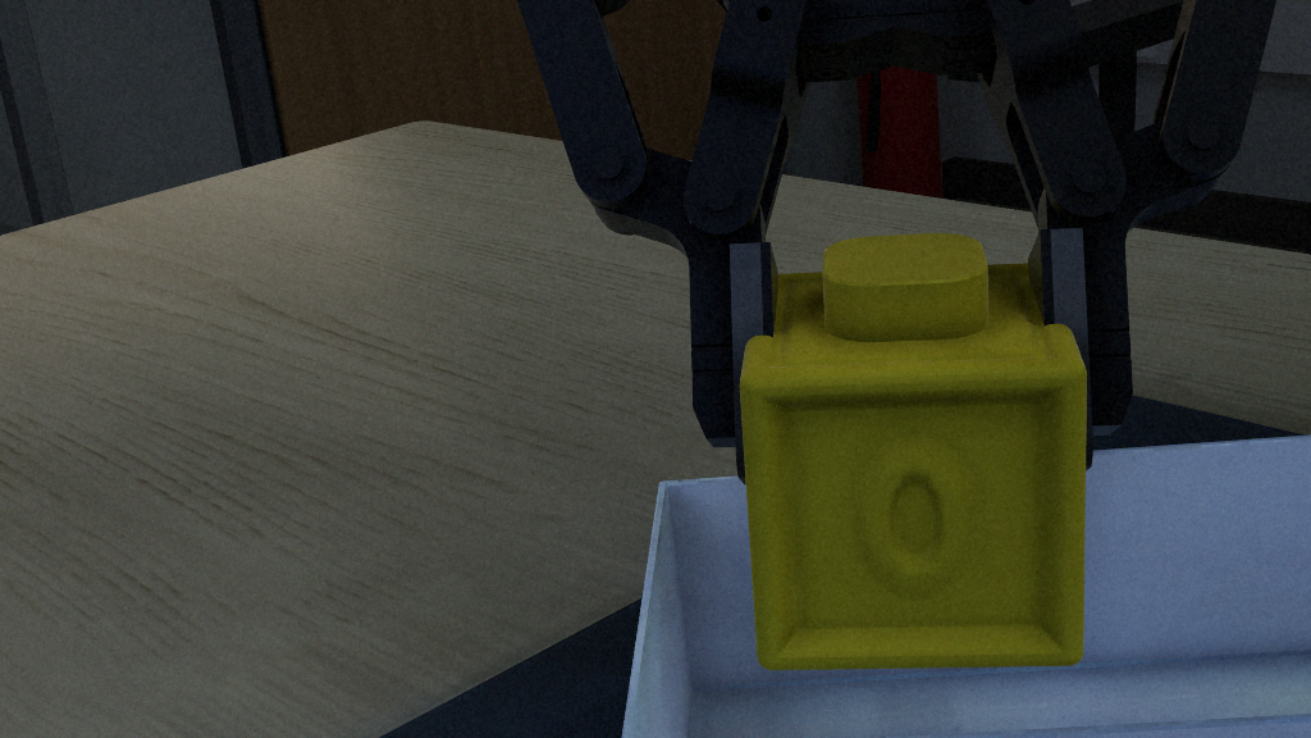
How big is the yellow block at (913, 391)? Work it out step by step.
Physical size: about 7.0 cm
Edges: (911, 234), (917, 668)
Size in the image = sqrt((917 - 911)^2 + (668 - 234)^2) = 434 px
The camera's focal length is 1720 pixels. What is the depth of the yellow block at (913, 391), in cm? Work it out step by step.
Depth = focal length * physical size / size in the image = 1720 * 7.0 / 434 = 27.7 cm
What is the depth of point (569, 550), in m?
0.419
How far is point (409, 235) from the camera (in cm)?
70.7
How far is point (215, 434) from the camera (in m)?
0.517
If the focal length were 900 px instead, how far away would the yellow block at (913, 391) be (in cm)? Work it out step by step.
Depth = focal length * physical size / size in the image = 900 * 7.0 / 434 = 14.5 cm
